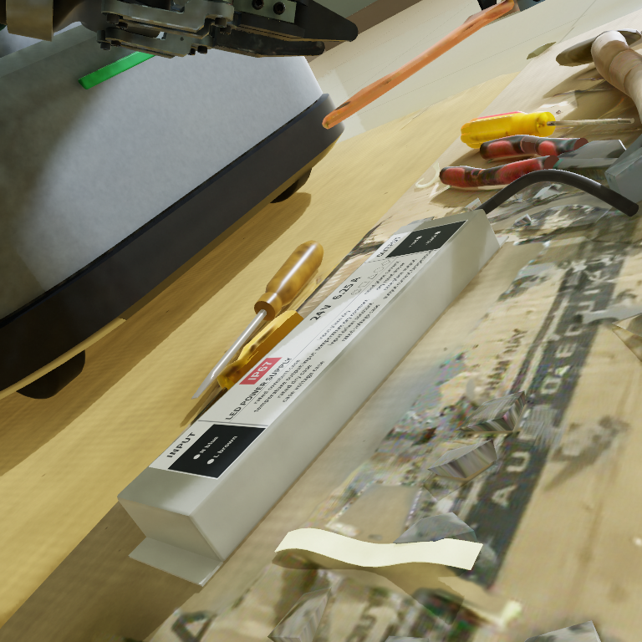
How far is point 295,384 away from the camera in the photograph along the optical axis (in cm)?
33.0

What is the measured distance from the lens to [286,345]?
1.241ft

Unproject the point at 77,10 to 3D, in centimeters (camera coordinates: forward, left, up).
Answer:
(33.1, 11.1, 14.2)

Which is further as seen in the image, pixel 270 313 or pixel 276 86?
pixel 276 86

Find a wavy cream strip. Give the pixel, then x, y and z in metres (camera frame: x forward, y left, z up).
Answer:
(394, 555), at (0.239, -0.024, -0.077)

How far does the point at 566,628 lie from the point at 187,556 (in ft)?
0.56

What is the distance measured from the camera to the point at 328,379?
327 mm

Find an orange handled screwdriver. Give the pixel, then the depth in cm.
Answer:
(268, 302), 51.7 cm

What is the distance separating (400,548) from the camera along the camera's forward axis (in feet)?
0.79

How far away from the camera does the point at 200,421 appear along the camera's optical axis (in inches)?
13.71

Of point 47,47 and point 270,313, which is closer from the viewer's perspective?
point 270,313

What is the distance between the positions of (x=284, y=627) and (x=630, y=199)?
10.95 inches

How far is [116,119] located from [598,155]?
0.37 m

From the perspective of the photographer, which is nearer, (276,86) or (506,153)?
(506,153)

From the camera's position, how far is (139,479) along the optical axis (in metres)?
0.33

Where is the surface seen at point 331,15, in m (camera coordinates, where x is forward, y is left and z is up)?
(0.346, -0.005, 0.146)

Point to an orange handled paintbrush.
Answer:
(494,14)

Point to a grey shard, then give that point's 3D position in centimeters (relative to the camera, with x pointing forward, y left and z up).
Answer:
(446, 524), at (23.3, -4.0, -6.5)

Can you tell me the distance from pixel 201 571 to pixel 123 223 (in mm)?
360

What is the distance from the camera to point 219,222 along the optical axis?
2.127ft

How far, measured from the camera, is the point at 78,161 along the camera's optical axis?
0.56m

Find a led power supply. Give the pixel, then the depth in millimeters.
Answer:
(282, 390), 331 millimeters
